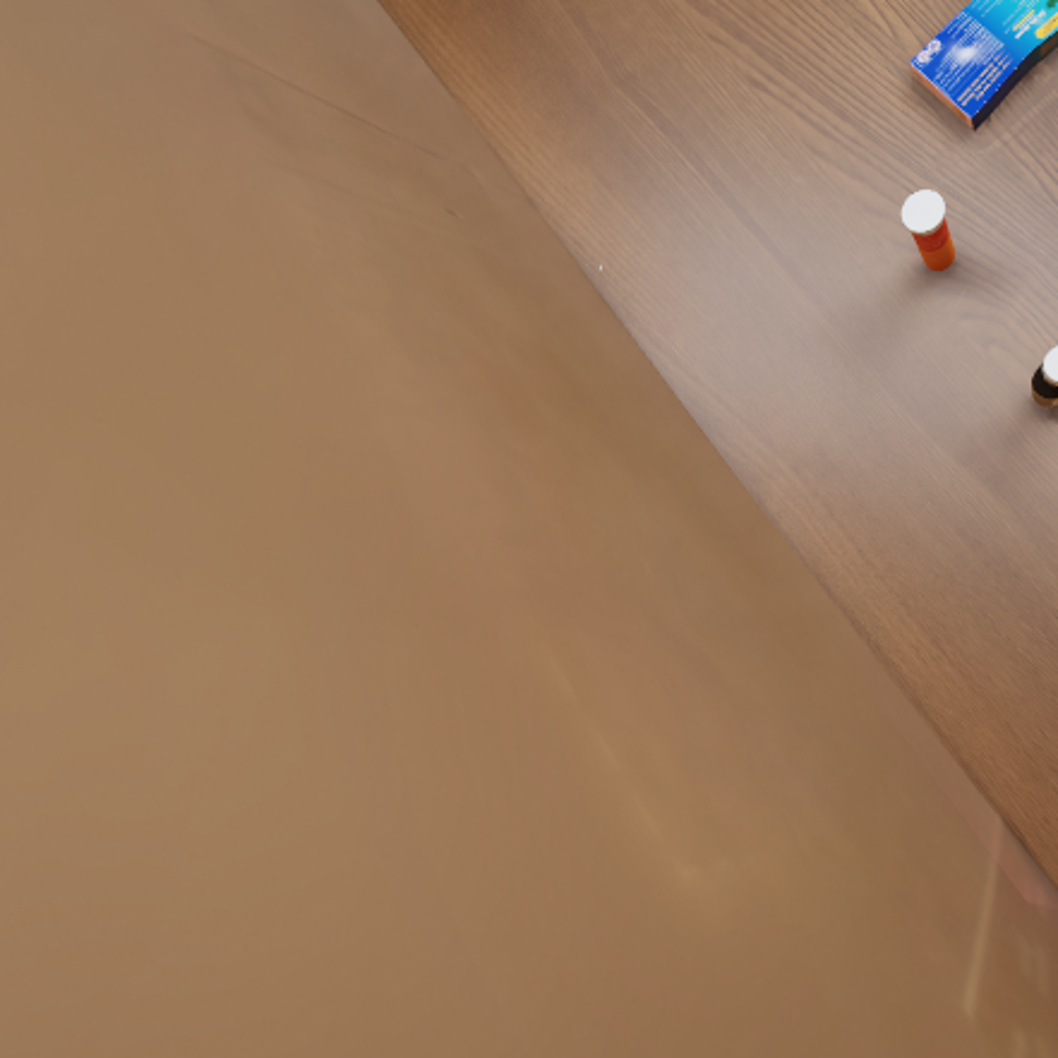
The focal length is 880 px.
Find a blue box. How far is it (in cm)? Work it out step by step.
Position in the image: (1028, 15)
Edge pixels: (962, 12), (1026, 73)
Apparent size = sqrt((1026 - 962)^2 + (73 - 12)^2) = 88 px
Physical size ≈ 7.9 cm
Depth = focal length * physical size / apparent size = 880 * 7.9 / 88 = 79.0 cm
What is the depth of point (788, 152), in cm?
87.7
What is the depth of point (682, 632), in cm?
59.6
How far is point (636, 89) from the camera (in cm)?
94.5
